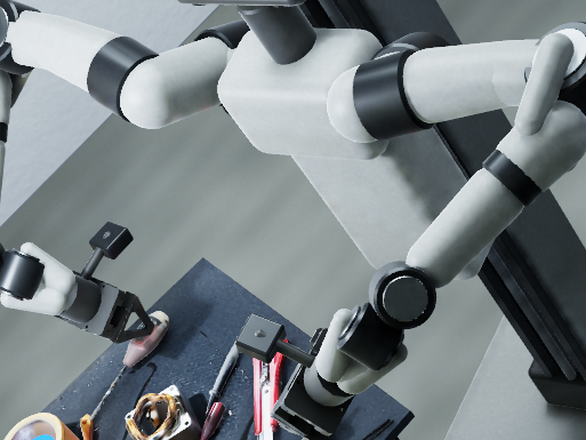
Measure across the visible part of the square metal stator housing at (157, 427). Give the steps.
Physical size ≈ 8.8 cm
Edges: (133, 439), (193, 410)
Size in pixels = sqrt((193 - 133)^2 + (439 - 410)^2) = 67 px
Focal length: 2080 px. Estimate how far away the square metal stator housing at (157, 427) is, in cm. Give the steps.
Distance = focal length * physical size / size in pixels = 2080 * 8.8 / 67 = 273.2 cm
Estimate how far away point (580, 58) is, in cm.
206.7
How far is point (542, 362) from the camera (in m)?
3.010
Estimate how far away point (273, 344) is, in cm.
221.5
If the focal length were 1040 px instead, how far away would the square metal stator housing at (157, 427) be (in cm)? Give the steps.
Distance = focal length * physical size / size in pixels = 1040 * 8.8 / 67 = 136.6 cm
